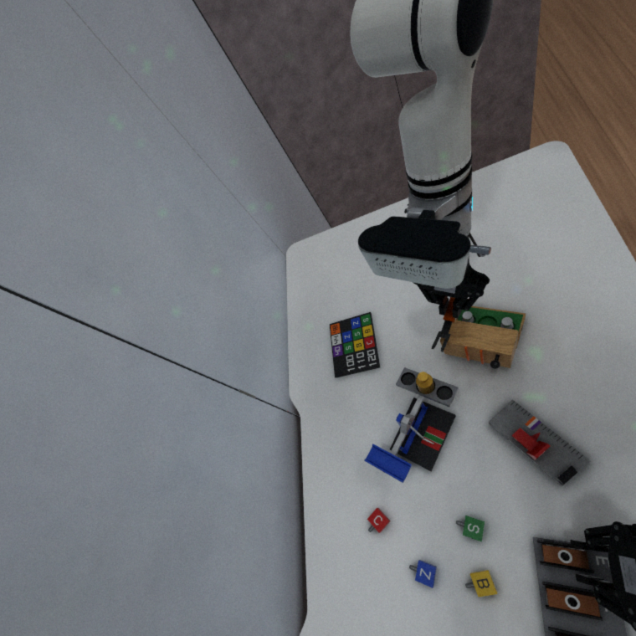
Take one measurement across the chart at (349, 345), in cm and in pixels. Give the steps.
Physical size ≈ 8.9 cm
Edges: (332, 348), (375, 341)
Size in pixels = √((375 - 332)² + (348 - 341)²) = 44 px
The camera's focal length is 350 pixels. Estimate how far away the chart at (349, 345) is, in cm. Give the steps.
Distance from the camera = focal length × physical size / size in pixels = 350 × 8.9 / 44 = 70.8 cm
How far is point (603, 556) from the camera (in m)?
0.416
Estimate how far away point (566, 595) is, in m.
0.405
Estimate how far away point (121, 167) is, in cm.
45.6
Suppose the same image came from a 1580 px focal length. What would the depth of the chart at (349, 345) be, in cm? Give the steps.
Distance from the camera = focal length × physical size / size in pixels = 1580 × 8.9 / 44 = 319.6 cm
